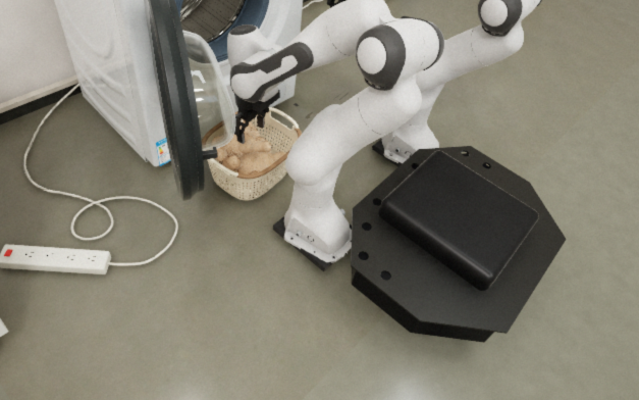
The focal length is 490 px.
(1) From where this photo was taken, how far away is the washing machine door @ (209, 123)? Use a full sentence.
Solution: The range from the camera to the washing machine door @ (209, 123) is 101 centimetres.
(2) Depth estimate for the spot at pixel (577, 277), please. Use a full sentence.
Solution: In camera coordinates, the spot at pixel (577, 277) has a depth of 150 centimetres.
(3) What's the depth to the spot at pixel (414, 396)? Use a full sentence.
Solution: The spot at pixel (414, 396) appears at a camera distance of 121 centimetres.
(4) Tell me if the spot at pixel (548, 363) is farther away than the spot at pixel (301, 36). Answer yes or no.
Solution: Yes.
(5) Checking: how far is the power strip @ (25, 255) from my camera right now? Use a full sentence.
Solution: Looking through the camera, the power strip @ (25, 255) is about 127 centimetres away.
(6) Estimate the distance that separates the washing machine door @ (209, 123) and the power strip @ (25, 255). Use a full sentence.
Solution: distance from the washing machine door @ (209, 123) to the power strip @ (25, 255) is roughly 67 centimetres
